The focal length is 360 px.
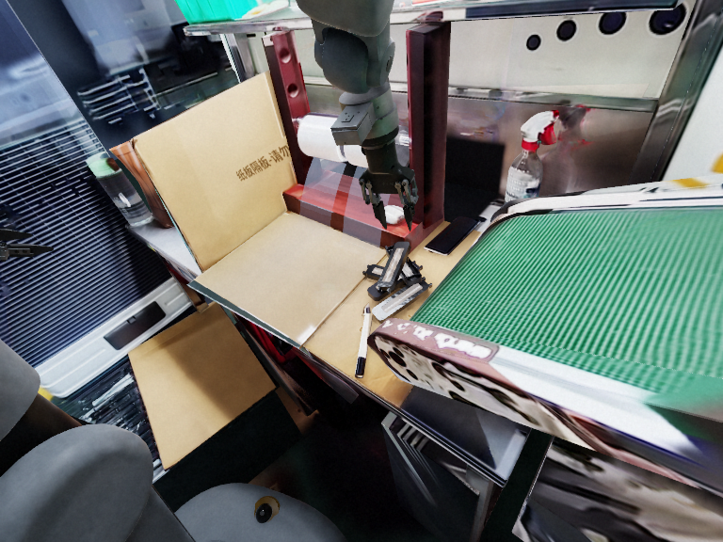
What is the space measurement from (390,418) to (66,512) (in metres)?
0.530

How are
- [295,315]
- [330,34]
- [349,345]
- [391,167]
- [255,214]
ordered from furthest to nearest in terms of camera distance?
[255,214], [295,315], [349,345], [391,167], [330,34]

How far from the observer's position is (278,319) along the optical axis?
674 mm

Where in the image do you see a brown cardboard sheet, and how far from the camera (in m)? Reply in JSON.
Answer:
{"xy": [216, 389], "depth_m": 1.053}

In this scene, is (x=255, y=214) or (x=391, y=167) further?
(x=255, y=214)

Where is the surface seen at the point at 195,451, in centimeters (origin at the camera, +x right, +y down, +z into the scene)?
(-44.7, 48.5, 95.6)

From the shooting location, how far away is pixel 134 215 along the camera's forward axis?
3.394ft

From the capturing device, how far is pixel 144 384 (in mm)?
1105

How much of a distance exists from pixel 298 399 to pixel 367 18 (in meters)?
1.148

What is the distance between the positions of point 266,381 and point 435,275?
2.069 ft

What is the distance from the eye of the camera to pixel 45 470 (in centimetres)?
29.4

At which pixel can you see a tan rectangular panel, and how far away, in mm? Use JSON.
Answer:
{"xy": [281, 313], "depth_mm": 684}

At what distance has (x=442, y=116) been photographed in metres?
0.650

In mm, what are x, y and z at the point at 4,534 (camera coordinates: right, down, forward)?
(-271, 199, 269)

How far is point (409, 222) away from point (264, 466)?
3.328 feet

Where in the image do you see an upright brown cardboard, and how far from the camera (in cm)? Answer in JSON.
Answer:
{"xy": [220, 206], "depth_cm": 81.1}

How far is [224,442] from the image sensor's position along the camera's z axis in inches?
39.90

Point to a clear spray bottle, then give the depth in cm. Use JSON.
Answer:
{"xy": [527, 161], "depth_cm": 69.6}

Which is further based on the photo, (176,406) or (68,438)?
(176,406)

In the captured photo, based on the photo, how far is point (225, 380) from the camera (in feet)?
3.511

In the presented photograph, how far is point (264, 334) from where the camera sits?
121.6 centimetres
